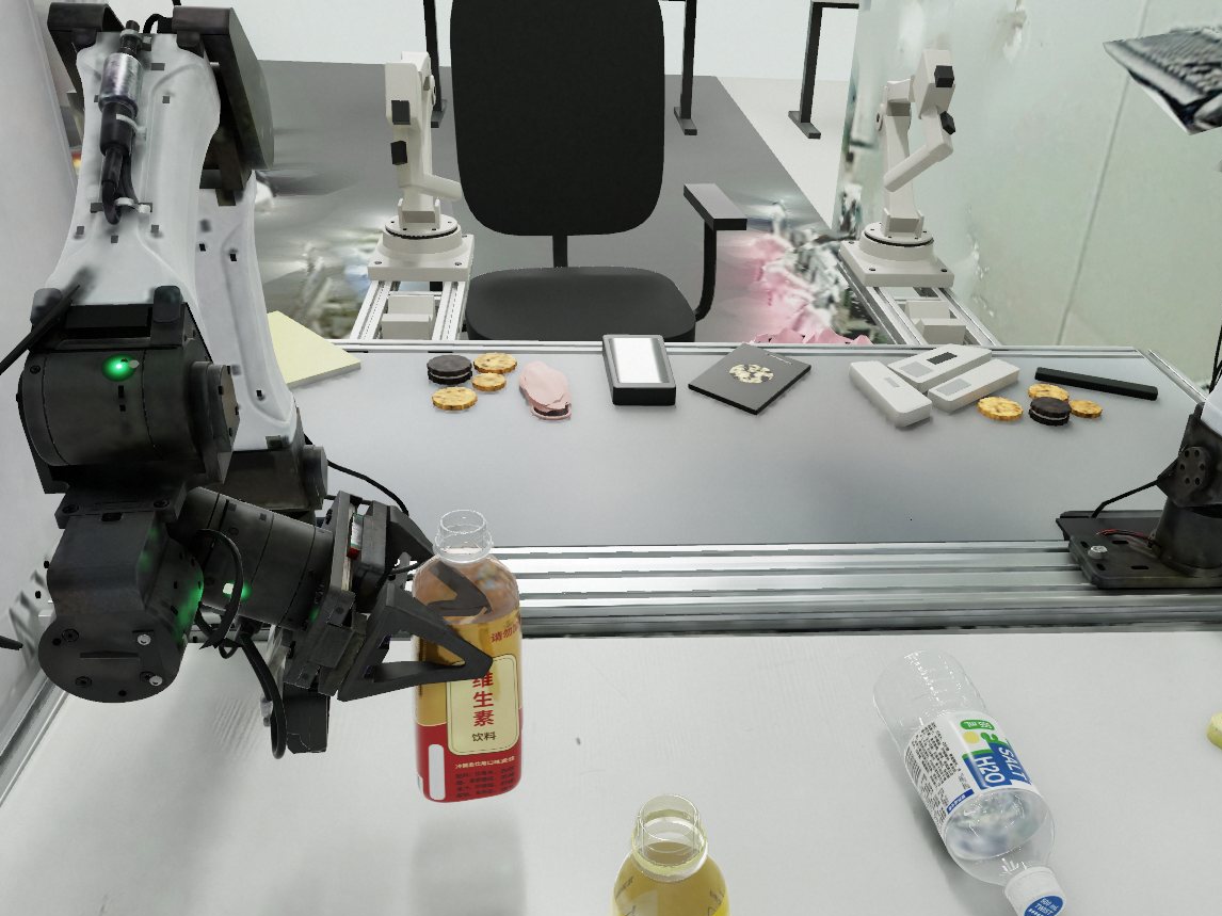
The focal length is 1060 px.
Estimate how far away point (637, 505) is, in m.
1.02
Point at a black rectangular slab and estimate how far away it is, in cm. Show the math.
Pixel: (640, 379)
Edges: (605, 370), (671, 370)
Span in the image = 671 − 605 = 66 px
Physical span ≈ 7.7 cm
Distance = focal length × physical span / span in the image = 1060 × 7.7 / 66 = 123.7 cm
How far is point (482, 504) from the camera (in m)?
1.01
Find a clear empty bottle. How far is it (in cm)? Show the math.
Pixel: (942, 729)
Edges: (920, 796), (1012, 748)
Span in the image = √((1012 − 920)² + (796 − 748)²) = 104 px
Physical span ≈ 6.7 cm
Distance = focal length × physical span / span in the image = 1060 × 6.7 / 104 = 68.3 cm
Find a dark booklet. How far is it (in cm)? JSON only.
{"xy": [735, 382], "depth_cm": 125.5}
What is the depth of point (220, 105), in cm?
61.3
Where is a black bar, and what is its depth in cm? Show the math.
Pixel: (1144, 392)
Edges: (1035, 372), (1158, 394)
Span in the image = √((1158 − 1035)² + (394 − 372)²) = 125 px
Physical span ≈ 14.4 cm
Distance = focal length × physical span / span in the image = 1060 × 14.4 / 125 = 122.1 cm
